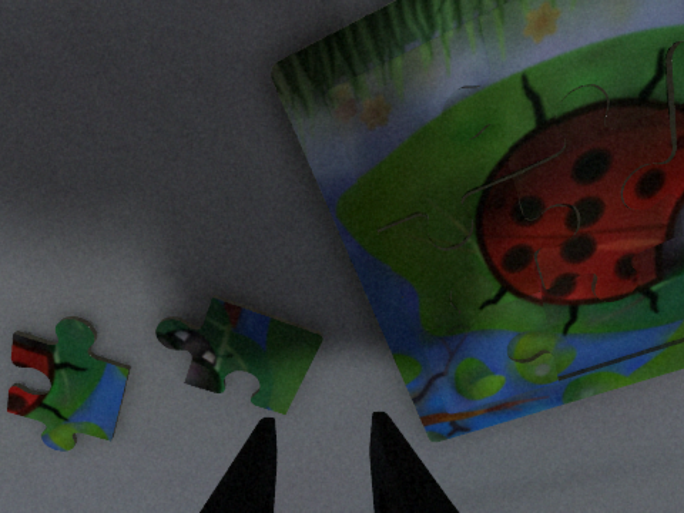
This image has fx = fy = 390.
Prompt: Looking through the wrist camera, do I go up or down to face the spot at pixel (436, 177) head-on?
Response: Up.

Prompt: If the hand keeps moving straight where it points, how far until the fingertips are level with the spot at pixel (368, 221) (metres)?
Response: Approx. 0.045 m.

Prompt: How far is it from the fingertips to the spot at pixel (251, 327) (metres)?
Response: Approx. 0.053 m.

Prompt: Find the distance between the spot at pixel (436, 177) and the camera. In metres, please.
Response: Approx. 0.111 m.

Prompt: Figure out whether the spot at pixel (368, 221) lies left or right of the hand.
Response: Right.

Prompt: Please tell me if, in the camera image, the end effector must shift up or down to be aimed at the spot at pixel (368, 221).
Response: Up.

